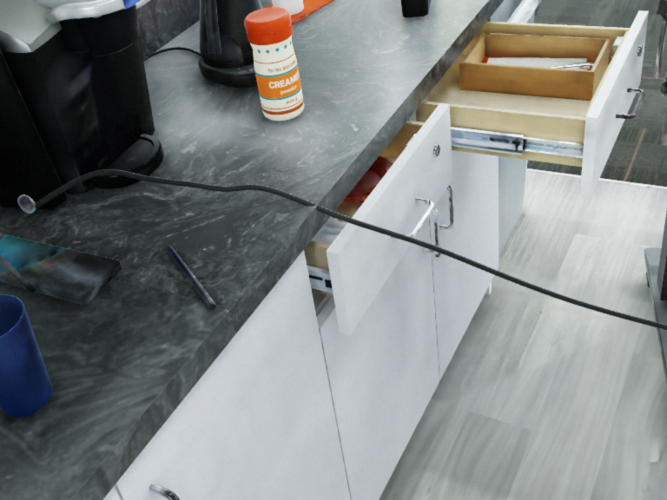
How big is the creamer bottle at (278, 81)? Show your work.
Physical size ≈ 13.0 cm
Endpoints: (271, 44), (286, 119)
Apparent size = √((286 - 271)² + (119 - 44)²) = 76 px
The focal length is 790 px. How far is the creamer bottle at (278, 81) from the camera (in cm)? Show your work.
Depth = focal length · physical size / apparent size = 790 · 13.0 / 76 = 135.1 cm
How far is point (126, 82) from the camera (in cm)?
122.9
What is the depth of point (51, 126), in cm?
113.8
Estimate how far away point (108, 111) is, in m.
1.207
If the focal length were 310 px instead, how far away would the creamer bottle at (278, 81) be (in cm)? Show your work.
Depth = focal length · physical size / apparent size = 310 · 13.0 / 76 = 53.0 cm
